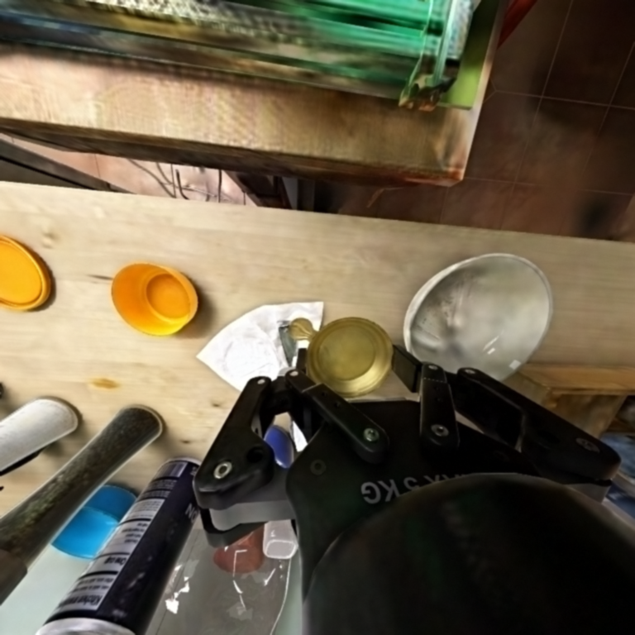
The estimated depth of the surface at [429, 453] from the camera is 7 cm.
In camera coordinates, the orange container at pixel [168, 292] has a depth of 21 cm.
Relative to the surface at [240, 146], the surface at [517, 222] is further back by 83 cm.
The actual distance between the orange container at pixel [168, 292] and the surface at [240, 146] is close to 19 cm.
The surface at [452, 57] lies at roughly 17 cm from the camera.
